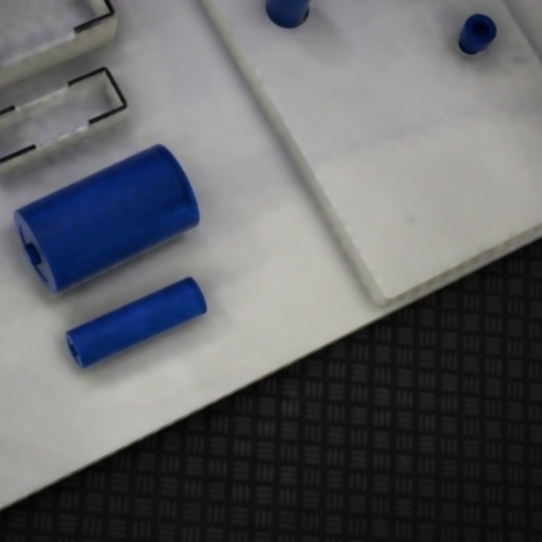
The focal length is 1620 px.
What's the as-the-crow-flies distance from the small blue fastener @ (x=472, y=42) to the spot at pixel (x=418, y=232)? Roughly 7.7 centimetres in a straight line.
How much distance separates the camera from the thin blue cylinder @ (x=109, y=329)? Roughly 57.2 centimetres from the viewpoint.
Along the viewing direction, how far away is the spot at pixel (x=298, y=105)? Maybe 61.3 centimetres.
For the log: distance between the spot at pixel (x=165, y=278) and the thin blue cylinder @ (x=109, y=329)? 3.6 centimetres
